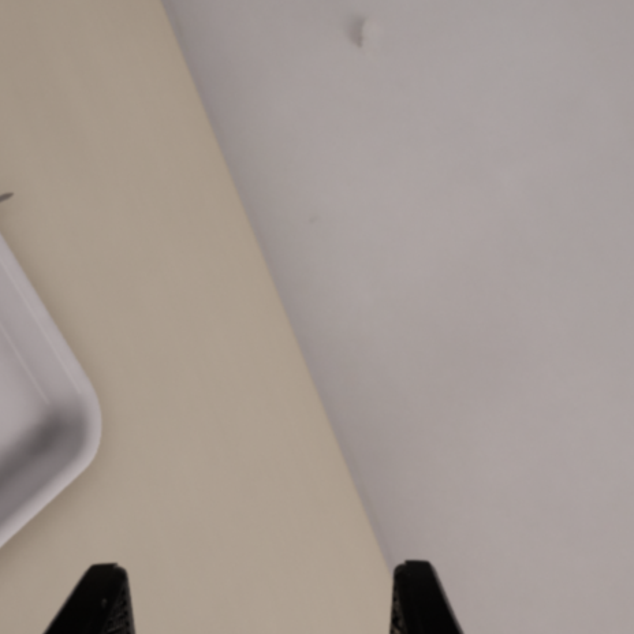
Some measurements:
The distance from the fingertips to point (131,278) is 0.284m.
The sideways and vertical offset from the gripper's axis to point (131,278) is 0.084m left and 0.071m down.
